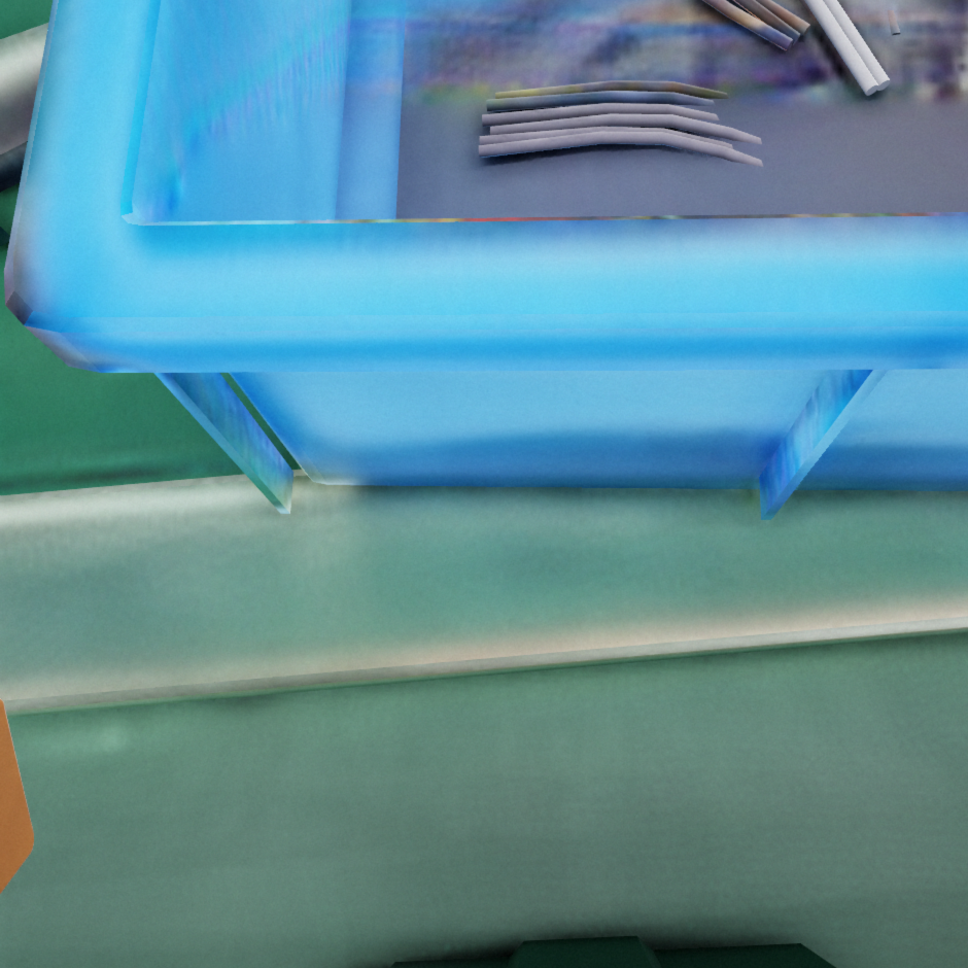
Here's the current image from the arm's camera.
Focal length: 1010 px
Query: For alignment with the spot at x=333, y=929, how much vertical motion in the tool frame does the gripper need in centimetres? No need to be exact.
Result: 11 cm down
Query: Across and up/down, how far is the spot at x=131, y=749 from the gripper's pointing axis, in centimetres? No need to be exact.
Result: 9 cm left / 8 cm down
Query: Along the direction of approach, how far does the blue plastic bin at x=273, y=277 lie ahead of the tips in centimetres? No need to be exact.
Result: 6 cm
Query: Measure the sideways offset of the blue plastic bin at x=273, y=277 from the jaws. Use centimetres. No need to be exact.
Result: 3 cm left
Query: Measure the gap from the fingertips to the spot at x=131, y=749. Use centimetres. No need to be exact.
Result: 18 cm
